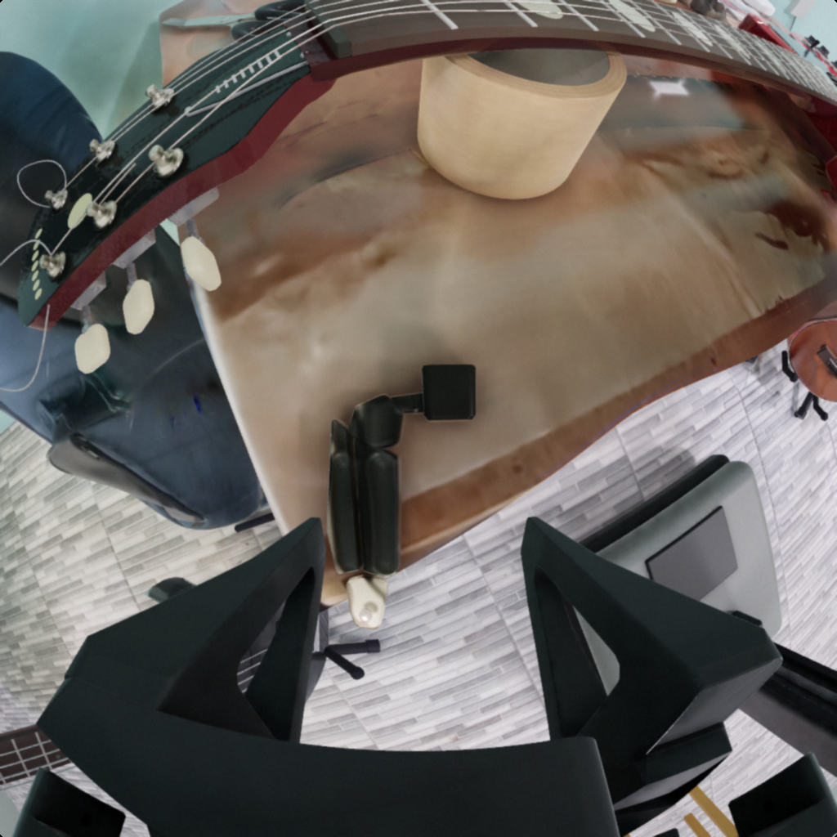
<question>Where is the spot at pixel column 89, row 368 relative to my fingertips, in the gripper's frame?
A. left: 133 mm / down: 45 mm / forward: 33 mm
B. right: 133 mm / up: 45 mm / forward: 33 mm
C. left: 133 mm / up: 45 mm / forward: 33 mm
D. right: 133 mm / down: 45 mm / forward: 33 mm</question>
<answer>C</answer>
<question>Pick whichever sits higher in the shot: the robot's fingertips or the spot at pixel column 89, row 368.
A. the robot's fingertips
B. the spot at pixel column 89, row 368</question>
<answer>B</answer>
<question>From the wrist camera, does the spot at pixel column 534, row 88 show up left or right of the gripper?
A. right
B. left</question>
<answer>A</answer>
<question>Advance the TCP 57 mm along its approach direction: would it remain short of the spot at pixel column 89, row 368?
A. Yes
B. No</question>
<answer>B</answer>
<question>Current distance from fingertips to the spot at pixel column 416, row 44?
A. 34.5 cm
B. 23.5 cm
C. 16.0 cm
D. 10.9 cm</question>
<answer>C</answer>
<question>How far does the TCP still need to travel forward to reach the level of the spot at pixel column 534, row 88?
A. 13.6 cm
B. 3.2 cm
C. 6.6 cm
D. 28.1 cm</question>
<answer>C</answer>
